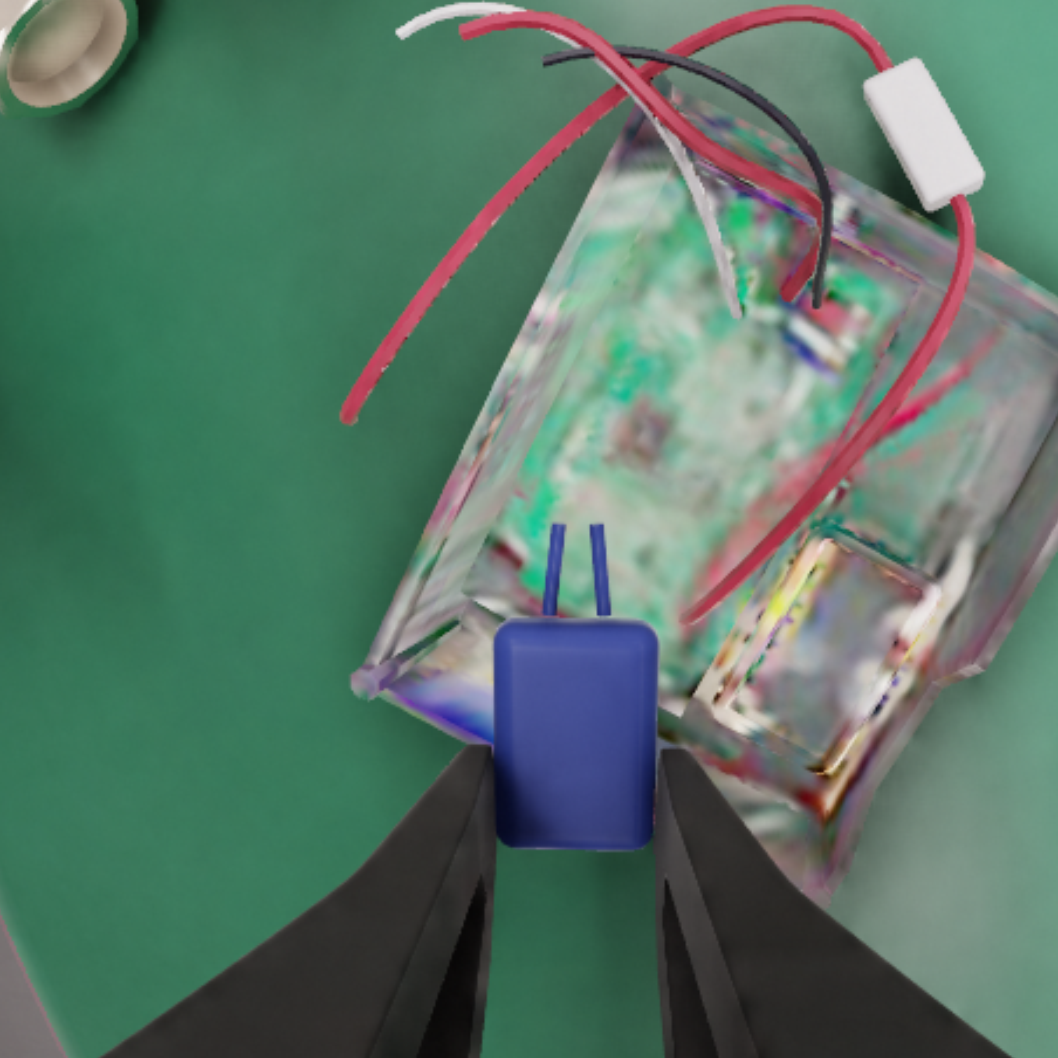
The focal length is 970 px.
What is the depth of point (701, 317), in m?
0.137
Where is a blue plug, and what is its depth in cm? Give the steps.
Location: (595, 729)
Endpoints: (494, 685), (657, 685)
Apparent span = 657 − 494 = 163 px
Real span ≈ 1.7 cm
Depth = focal length × real span ÷ apparent span = 970 × 1.7 ÷ 163 = 10.1 cm
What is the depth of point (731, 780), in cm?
15.3
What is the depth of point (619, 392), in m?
0.140
